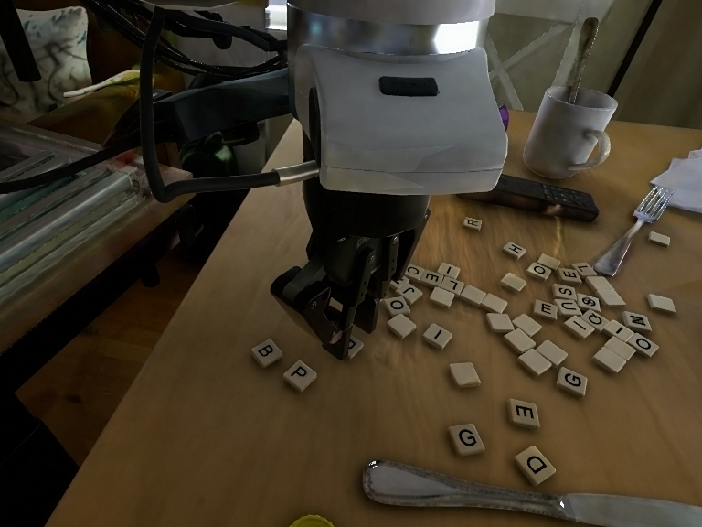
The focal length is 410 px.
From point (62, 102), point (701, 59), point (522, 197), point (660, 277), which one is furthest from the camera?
point (62, 102)

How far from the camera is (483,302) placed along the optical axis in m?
0.385

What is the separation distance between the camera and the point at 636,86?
1.465 metres

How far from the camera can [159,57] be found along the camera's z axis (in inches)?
14.57

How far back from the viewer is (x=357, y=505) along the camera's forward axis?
249 millimetres

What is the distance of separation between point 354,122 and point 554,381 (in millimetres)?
287

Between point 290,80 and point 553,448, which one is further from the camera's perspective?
point 553,448

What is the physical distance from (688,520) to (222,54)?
1.693 m

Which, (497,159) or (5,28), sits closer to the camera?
(497,159)

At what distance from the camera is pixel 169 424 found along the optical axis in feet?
0.892

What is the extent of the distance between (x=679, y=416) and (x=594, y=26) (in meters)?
0.483

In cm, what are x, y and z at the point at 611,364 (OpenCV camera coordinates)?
(20.6, 8.1, 34.5)

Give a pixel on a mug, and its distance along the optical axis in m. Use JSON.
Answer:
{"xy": [583, 121], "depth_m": 0.520}

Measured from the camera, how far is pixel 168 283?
56.33 inches

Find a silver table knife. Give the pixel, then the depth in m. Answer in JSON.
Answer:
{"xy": [425, 485], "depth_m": 0.255}

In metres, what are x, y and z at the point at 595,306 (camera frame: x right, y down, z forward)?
(0.221, 0.040, 0.394)

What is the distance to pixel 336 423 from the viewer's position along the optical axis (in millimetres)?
287

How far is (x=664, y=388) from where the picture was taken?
1.114 ft

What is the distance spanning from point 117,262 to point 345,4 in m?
0.365
